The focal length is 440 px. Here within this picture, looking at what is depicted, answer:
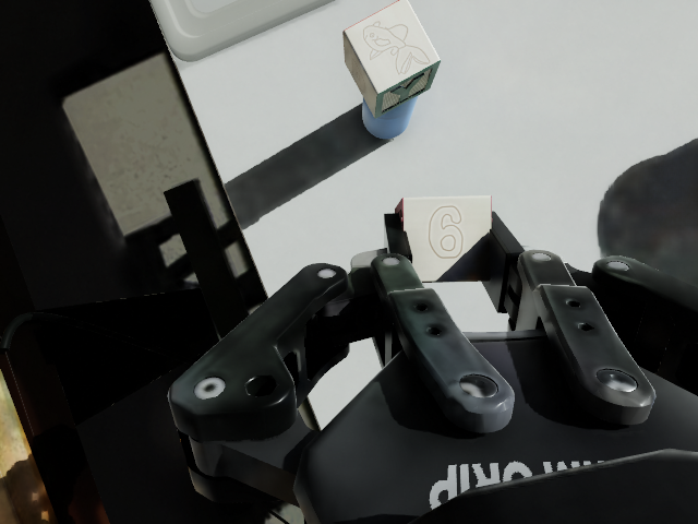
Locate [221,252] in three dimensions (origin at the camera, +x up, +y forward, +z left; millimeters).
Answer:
(21, 1020, 292)

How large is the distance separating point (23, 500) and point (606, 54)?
1.498 feet

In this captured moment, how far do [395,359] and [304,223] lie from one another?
187 mm

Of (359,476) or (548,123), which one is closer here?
(359,476)

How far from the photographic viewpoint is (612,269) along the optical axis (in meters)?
0.12

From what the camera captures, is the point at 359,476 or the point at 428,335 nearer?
the point at 359,476

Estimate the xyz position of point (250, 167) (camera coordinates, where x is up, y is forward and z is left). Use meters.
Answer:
(0.058, 0.274, 0.061)

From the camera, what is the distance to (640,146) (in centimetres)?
26.8

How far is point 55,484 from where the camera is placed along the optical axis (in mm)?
314

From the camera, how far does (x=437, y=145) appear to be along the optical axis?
271 mm

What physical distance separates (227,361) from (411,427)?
0.04 meters

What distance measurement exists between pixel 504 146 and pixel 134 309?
2.029 ft

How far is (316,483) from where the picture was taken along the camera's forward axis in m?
0.07

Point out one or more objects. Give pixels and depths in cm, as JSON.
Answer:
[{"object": "cube", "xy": [401, 60], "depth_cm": 18.2}]

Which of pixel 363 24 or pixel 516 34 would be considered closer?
pixel 363 24

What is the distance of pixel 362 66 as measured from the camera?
182 millimetres

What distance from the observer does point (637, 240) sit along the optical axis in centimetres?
26.7

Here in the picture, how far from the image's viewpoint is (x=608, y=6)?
0.27 meters
